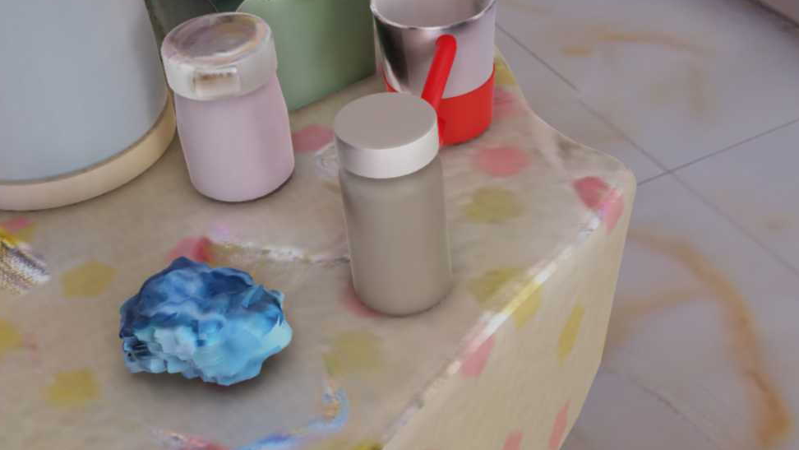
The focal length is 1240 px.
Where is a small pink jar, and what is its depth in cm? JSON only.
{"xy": [245, 145], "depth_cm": 69.7}
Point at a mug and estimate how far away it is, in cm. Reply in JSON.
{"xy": [443, 36], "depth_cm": 69.5}
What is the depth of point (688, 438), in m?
1.553
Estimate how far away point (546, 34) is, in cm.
237.3
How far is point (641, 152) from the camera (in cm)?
204.2
